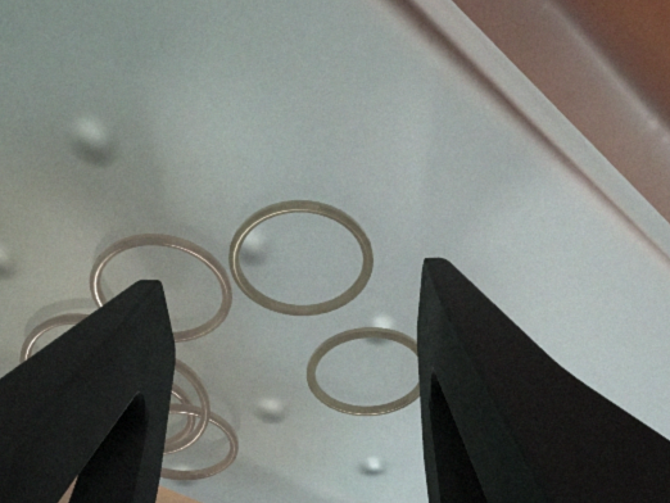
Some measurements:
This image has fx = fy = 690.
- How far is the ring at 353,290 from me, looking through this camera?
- 98 mm.
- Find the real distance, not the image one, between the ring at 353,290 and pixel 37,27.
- 51 mm.
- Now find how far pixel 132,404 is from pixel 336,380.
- 39 mm.
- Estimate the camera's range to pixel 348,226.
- 91 mm.
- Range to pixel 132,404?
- 83 mm.
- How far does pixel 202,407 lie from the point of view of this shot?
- 109 mm.
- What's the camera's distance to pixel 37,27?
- 77 mm.
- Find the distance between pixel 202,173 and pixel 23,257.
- 30 mm.
